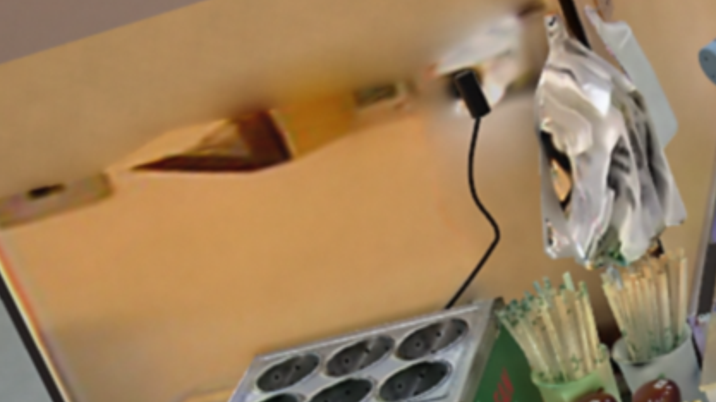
how far away is the wrapped chopsticks located at x=552, y=332 from the camera in this shot
Use m. Return JSON. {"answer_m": 2.52}
distance the wrapped chopsticks located at x=552, y=332 and pixel x=667, y=170
Use m. Return JSON. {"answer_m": 0.27}
Measure the straight-line distance from pixel x=315, y=354 to pixel x=328, y=380. Use m. Return JSON. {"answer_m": 0.10}
For this image, determine the depth of pixel x=655, y=370. Use m. Return JSON. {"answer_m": 2.47}
Pixel x=606, y=236 — depth (m)? Return JSON. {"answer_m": 2.45}
How far off is pixel x=315, y=354 from whoever took this picture (m)? Return JSON. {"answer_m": 2.66}
